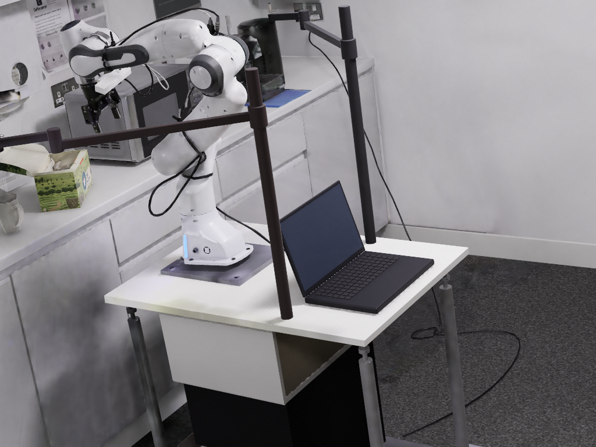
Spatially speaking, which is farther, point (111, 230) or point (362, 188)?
point (111, 230)

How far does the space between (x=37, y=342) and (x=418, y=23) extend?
229.2cm

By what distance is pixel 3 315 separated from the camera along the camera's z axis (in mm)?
3491

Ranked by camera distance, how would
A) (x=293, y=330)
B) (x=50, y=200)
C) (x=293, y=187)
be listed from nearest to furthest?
(x=293, y=330) < (x=50, y=200) < (x=293, y=187)

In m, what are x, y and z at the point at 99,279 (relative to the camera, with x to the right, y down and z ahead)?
(-0.642, 0.180, 3.837)

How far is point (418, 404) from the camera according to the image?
4152 mm

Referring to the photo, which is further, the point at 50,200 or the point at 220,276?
the point at 50,200

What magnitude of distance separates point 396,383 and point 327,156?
1117mm

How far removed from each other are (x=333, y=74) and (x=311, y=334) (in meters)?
2.16

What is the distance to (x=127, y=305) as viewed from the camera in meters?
3.45

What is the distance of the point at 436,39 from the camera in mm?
5037

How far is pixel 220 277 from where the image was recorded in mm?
3459

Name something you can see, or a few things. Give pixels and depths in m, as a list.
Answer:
- laptop (369, 279): 3.286 m
- mug (15, 213): 3.634 m

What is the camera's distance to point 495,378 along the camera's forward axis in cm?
425.1

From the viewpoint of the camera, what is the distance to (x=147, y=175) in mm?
4038

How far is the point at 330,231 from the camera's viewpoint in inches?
132.65

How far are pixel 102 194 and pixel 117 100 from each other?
0.40 metres

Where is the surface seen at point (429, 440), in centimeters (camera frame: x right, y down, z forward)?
(43.7, 71.8, 392.2)
